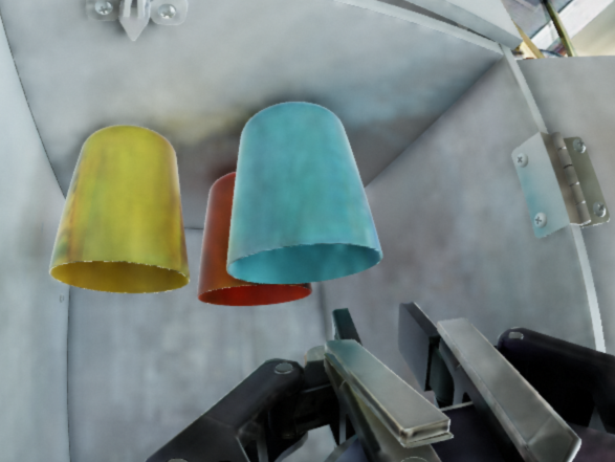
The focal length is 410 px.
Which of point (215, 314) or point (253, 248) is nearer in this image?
point (253, 248)

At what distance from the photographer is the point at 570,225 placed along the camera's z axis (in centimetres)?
15.1

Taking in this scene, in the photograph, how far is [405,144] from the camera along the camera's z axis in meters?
0.26

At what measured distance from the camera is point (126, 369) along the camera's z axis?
0.31m

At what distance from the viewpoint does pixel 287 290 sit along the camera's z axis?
0.984 feet

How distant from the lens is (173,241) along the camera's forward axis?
0.637 feet

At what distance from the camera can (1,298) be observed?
0.501 feet

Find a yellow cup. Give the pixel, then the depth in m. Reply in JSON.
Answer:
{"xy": [127, 255], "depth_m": 0.170}

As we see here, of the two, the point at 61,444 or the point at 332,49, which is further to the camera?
the point at 61,444

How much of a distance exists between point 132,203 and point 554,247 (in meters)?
0.20

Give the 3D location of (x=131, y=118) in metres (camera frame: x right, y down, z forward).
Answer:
(-0.097, -0.062, 0.203)

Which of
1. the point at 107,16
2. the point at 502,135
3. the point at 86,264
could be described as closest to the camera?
the point at 107,16

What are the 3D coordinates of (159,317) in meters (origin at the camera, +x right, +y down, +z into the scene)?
(-0.128, 0.077, 0.334)

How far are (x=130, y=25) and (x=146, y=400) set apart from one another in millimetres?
291

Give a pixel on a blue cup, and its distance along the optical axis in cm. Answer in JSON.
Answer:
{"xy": [303, 224], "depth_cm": 16.9}

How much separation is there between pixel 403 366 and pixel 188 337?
0.19 m

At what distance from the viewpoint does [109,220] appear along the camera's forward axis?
0.17m

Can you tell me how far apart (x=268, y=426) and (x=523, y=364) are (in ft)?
0.27

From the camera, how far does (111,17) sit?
133 mm
